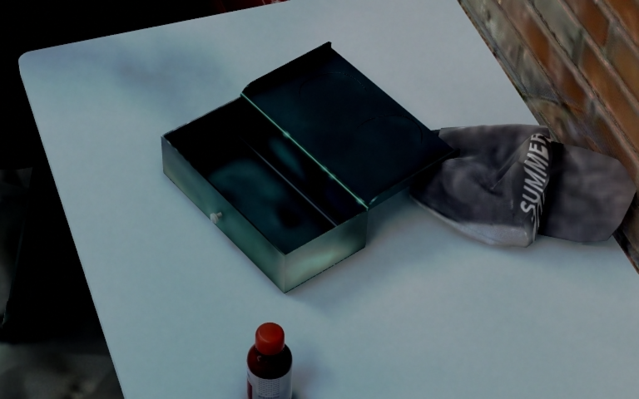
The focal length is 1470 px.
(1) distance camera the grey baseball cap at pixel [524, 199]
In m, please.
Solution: 1.7
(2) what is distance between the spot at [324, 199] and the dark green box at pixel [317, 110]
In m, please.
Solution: 0.1
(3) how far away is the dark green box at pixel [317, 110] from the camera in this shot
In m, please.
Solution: 1.8
